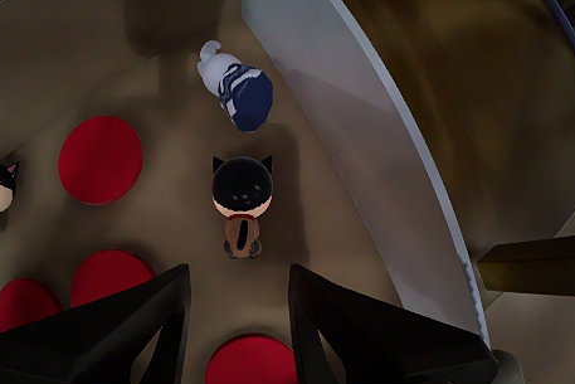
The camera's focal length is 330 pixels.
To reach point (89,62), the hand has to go left.
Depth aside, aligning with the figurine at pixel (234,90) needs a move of 0 cm left and 6 cm up.
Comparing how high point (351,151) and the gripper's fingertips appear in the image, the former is higher.
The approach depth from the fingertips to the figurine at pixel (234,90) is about 4 cm.
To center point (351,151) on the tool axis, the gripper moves 5 cm right and 4 cm up.
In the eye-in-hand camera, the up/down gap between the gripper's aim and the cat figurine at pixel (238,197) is 2 cm up.
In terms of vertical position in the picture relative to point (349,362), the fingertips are further up.
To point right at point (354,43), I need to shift 4 cm right and 8 cm up.
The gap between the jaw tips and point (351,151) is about 7 cm.
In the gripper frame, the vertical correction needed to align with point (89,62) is 8 cm up.
